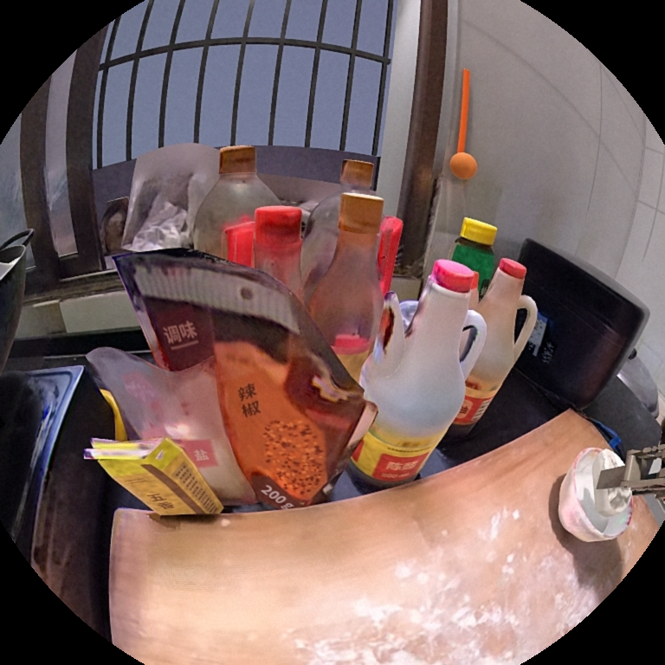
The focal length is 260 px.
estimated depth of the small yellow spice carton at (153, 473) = 122 mm
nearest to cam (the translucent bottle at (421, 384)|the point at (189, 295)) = The point at (189, 295)
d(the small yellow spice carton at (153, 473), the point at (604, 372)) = 558 mm
